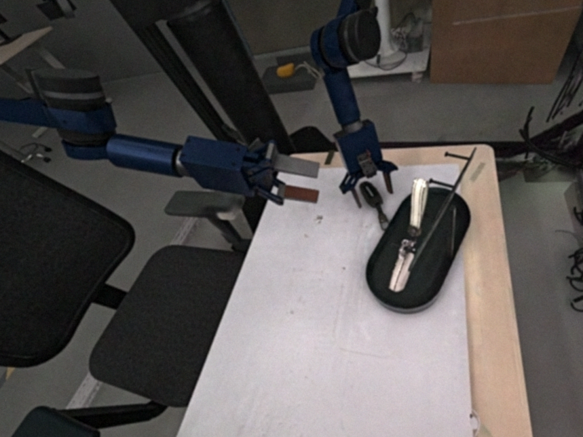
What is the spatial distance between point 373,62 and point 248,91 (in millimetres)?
1553

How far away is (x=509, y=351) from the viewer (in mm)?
392

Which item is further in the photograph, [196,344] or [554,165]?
[554,165]

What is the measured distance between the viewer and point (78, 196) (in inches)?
38.16

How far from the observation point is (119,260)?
1092 millimetres

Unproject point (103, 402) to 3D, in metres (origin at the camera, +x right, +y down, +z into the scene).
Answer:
(-0.807, 0.834, 1.408)

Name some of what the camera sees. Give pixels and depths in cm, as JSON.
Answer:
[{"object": "dark key fob", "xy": [372, 191], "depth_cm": 65.5}]

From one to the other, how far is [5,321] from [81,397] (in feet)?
2.601

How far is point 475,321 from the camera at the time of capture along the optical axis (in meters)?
0.437

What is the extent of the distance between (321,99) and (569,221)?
1.786 meters

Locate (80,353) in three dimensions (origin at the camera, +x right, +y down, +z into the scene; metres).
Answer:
(-1.031, 0.699, 1.630)

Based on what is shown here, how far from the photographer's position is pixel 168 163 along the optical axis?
421mm

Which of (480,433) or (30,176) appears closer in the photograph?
(480,433)

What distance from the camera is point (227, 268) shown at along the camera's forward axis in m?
0.981

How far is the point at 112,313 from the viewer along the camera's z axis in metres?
1.705

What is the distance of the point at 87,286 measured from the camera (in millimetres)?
1039

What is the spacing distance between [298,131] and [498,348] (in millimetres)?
1197

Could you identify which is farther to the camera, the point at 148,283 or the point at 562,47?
the point at 562,47
